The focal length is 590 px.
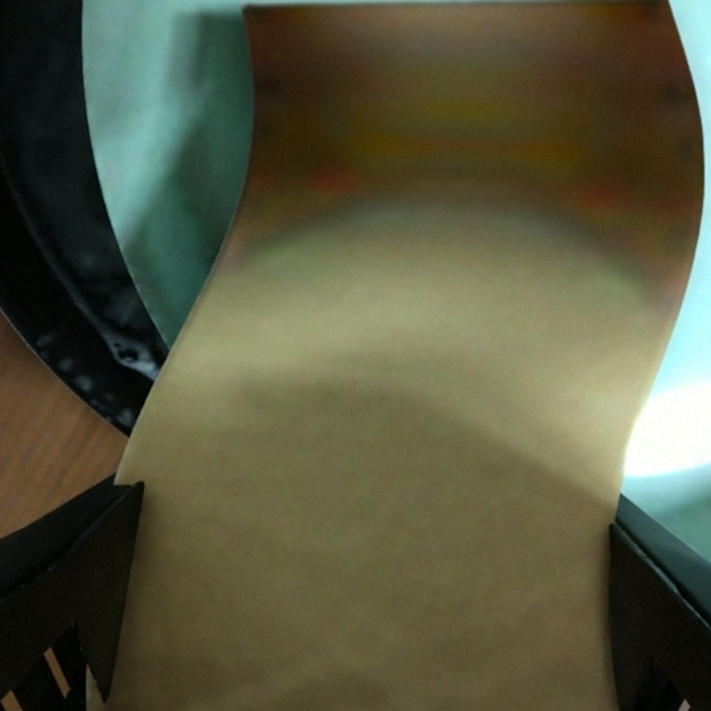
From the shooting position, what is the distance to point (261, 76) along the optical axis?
89 mm

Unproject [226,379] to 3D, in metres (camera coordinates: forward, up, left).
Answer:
(0.078, -0.003, 0.017)

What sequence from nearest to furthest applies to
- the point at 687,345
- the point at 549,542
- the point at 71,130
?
1. the point at 549,542
2. the point at 687,345
3. the point at 71,130

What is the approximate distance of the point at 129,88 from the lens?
11.3cm

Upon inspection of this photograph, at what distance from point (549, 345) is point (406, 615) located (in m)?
0.038

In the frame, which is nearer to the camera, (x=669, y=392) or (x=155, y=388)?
(x=155, y=388)

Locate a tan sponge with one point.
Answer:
(422, 456)

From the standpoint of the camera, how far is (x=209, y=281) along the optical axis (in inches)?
3.20

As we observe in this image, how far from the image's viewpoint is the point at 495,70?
84 millimetres

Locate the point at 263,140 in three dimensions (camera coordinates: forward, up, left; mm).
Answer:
(86, 31, 13)

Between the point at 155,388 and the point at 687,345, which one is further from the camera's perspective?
the point at 687,345

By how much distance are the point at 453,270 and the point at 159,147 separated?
2.90 inches

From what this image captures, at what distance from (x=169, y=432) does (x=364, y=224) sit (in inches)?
1.50

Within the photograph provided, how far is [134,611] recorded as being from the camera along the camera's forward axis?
0.072 metres

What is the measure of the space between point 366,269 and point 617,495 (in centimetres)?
4.2

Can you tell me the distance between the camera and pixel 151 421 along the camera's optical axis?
7.7 centimetres

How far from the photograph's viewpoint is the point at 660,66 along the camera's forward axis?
8.1cm

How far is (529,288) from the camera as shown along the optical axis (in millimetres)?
77
